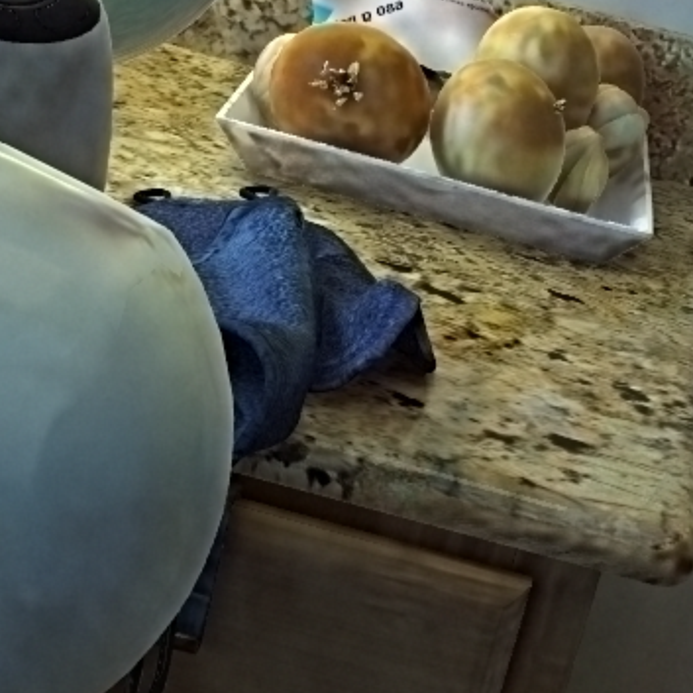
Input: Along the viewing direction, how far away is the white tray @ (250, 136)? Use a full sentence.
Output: Seen from the camera, the white tray @ (250, 136) lies at a depth of 129.2 centimetres.
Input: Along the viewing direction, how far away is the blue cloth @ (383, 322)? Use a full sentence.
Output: Seen from the camera, the blue cloth @ (383, 322) lies at a depth of 100.3 centimetres.
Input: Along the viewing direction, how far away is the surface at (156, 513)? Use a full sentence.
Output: Seen from the camera, the surface at (156, 513) lies at a depth of 34.8 centimetres.
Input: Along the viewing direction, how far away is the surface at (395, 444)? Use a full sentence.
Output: Seen from the camera, the surface at (395, 444) lies at a depth of 97.1 centimetres.
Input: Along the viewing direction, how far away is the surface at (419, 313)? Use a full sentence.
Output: Seen from the camera, the surface at (419, 313) lies at a depth of 101.9 centimetres.
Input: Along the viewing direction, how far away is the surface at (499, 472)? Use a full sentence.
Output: Seen from the camera, the surface at (499, 472) lies at a depth of 96.9 centimetres.
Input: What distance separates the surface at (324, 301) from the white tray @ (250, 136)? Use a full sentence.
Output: The distance from the surface at (324, 301) to the white tray @ (250, 136) is 26.2 centimetres.
